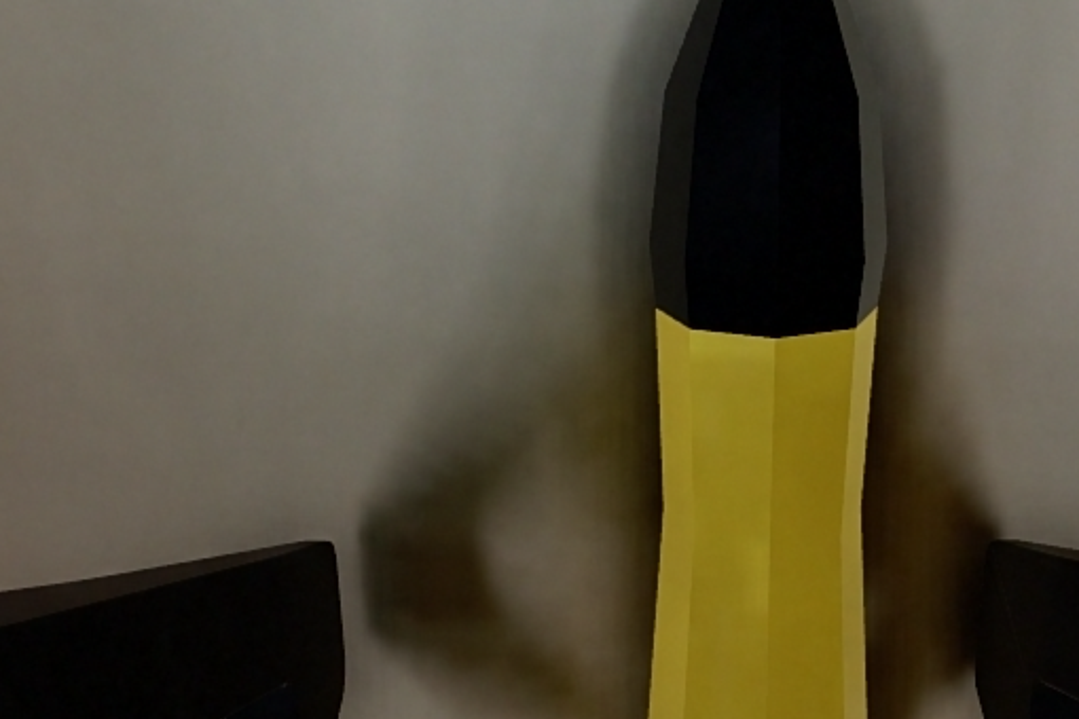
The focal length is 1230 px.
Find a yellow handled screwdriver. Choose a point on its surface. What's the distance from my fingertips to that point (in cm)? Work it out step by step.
Where the fingertips would meet: at (660, 610), depth ≈ 10.9 cm
Yellow handled screwdriver: at (741, 605), depth ≈ 9.5 cm
Forward = object depth - fingertip depth = 9.5 - 10.9 = -1.4 cm
Right of the fingertips ≈ 0.6 cm
Down from the fingertips ≈ -0.3 cm
Straight-line distance = √(forward² + right² + down²) = √((-1.4)² + 0.6² + (-0.3)²) = 1.6 cm
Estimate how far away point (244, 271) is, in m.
0.106
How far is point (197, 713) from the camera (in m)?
0.076
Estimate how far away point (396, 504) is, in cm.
11.2
